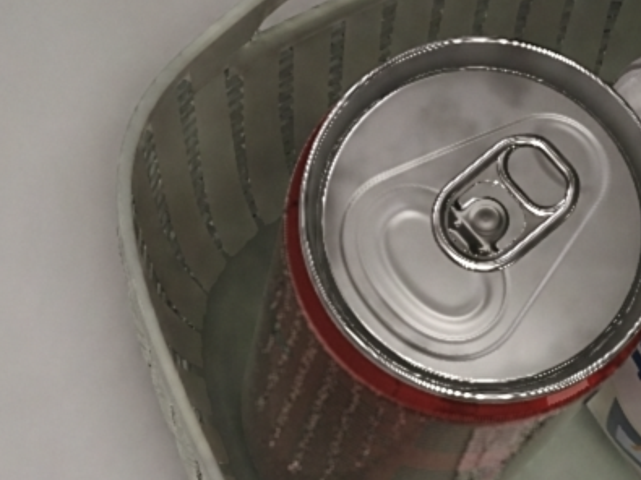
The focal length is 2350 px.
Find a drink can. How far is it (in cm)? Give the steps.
Position in the image: (447, 295)
Opposite edges: (300, 152), (572, 417)
Apparent size = √((572 − 300)² + (417 − 152)²) = 380 px
True size ≈ 5.5 cm
Distance from the camera = focal length × true size ÷ apparent size = 2350 × 5.5 ÷ 380 = 34.0 cm
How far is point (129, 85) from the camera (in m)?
0.486
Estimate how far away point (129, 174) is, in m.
0.384
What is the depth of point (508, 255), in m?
0.332
